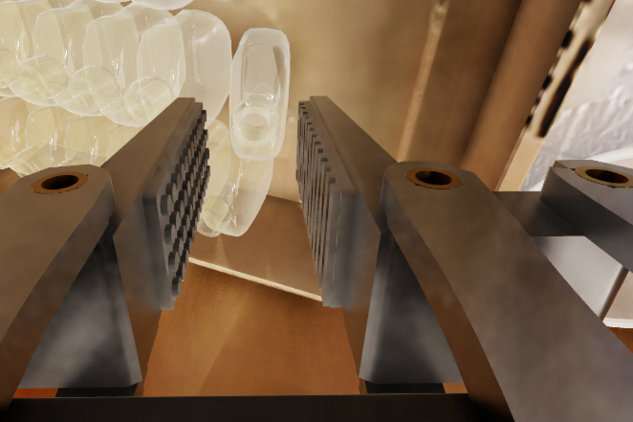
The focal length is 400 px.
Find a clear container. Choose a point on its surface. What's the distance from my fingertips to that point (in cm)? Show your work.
Where the fingertips would meet: at (252, 142), depth ≈ 10.6 cm
Clear container: at (254, 89), depth ≈ 10.9 cm
Ahead = object depth - fingertip depth = 10.9 - 10.6 = 0.3 cm
Right of the fingertips ≈ 0.0 cm
Down from the fingertips ≈ -1.5 cm
Straight-line distance = √(ahead² + right² + down²) = √(0.3² + 0.0² + (-1.5)²) = 1.5 cm
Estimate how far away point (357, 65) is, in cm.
13.2
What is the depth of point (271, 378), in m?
0.12
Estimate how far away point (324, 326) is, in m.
0.14
